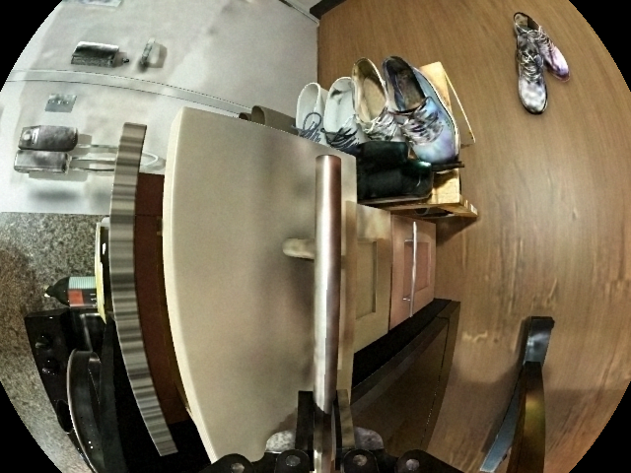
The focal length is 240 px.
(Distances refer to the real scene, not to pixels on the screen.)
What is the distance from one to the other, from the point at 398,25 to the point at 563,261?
47.95 inches

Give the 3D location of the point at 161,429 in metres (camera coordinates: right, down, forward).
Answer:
(-0.132, 0.164, 0.126)

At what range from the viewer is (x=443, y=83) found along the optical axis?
32.3 cm

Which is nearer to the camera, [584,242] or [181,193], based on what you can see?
[181,193]

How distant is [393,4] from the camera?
79.1 cm

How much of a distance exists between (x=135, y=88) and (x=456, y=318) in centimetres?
130.9

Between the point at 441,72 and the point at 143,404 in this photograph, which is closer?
the point at 143,404

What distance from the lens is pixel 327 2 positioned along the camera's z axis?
104.1cm

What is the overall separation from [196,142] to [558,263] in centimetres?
87.4

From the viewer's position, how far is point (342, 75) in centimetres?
105.7

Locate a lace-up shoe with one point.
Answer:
(440, 136)

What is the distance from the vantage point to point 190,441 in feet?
0.49

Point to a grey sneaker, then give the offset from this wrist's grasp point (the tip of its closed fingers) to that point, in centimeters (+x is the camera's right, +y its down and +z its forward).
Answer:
[530, 72], offset (68.1, -60.7, 30.1)

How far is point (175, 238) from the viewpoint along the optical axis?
0.07m

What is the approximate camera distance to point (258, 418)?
9.7 centimetres

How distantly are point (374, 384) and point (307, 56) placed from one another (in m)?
1.52

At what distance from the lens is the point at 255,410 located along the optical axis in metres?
0.10

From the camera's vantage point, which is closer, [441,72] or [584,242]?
[441,72]

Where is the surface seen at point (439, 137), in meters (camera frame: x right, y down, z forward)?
(0.185, -0.149, 0.304)
